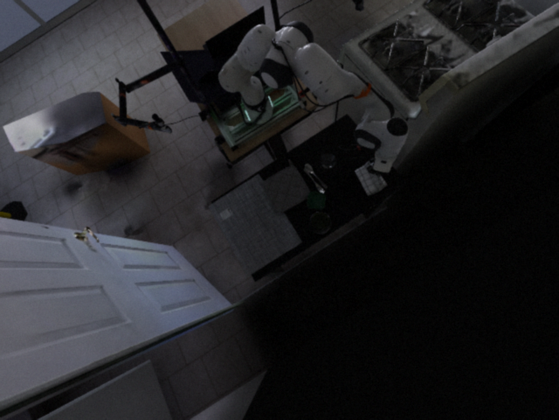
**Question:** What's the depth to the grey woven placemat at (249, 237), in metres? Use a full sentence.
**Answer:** The depth at the grey woven placemat at (249, 237) is 1.23 m.

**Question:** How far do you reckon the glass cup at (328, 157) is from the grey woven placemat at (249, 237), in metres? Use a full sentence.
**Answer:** The distance separating the glass cup at (328, 157) and the grey woven placemat at (249, 237) is roughly 0.59 m.

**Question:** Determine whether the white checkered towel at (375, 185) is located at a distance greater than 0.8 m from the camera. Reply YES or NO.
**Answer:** YES

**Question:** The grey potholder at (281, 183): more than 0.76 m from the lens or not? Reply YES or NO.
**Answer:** YES

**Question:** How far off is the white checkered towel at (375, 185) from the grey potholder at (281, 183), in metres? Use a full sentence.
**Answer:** The white checkered towel at (375, 185) lies at a distance from the grey potholder at (281, 183) of about 0.47 m.

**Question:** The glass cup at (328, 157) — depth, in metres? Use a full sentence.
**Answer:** Relative to the camera, the glass cup at (328, 157) sits at a depth of 1.25 m.

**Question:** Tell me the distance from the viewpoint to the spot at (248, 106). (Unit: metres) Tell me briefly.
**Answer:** The spot at (248, 106) is at a depth of 1.22 m.

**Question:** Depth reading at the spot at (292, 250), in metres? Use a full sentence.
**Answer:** The z-distance from the camera to the spot at (292, 250) is 1.18 m.

